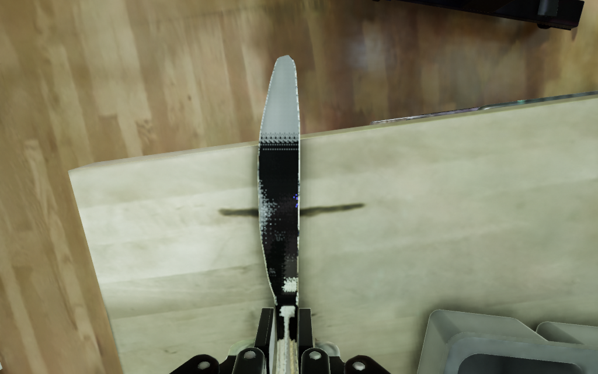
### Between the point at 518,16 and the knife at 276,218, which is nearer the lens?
the knife at 276,218

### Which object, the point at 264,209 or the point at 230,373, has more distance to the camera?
the point at 264,209

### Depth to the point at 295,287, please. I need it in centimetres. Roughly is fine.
~17 cm

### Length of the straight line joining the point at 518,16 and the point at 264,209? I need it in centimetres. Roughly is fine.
~109 cm

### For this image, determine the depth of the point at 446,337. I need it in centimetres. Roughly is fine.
~16 cm

